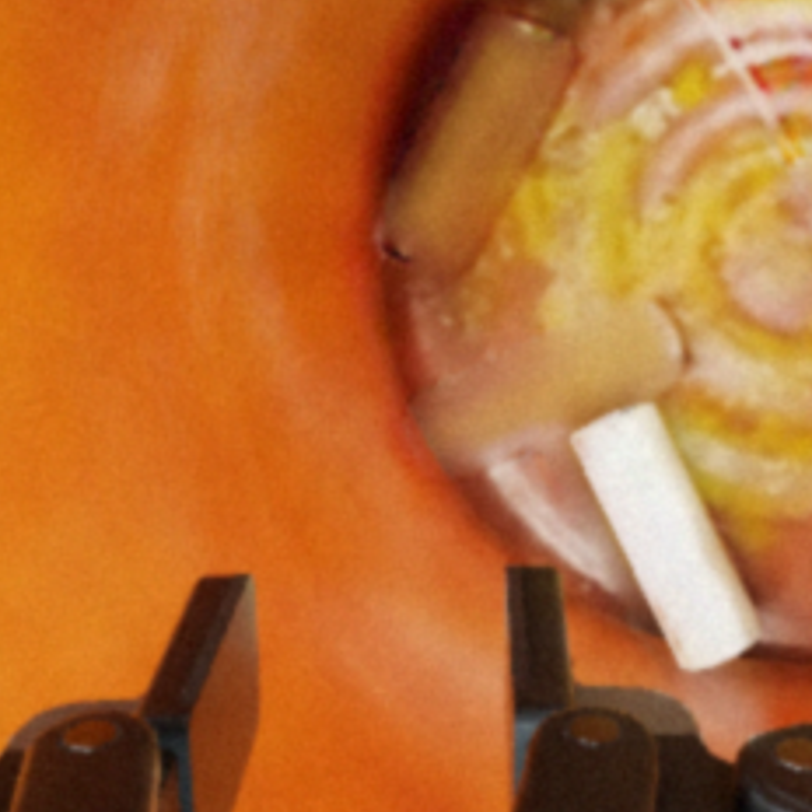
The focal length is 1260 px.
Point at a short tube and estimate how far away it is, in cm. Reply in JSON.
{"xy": [677, 523], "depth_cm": 29.1}
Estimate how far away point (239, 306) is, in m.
0.264
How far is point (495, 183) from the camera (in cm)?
31.4
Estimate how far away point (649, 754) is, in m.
0.116
